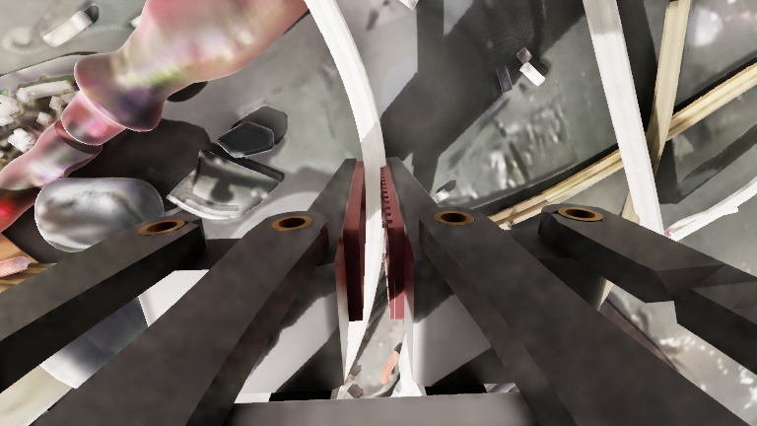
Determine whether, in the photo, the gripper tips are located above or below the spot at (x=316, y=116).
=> Below
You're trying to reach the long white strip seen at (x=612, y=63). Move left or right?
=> Right
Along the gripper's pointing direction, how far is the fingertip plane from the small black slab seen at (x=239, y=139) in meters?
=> Approximately 0.011 m
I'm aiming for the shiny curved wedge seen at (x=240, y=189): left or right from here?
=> Left
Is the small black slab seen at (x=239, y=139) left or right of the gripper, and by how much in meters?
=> 0.055 m left
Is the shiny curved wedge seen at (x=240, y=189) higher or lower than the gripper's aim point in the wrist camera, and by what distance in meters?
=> 0.004 m down
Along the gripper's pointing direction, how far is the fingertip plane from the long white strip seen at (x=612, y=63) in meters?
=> Approximately 0.006 m
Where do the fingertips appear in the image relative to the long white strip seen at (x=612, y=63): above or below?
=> Below
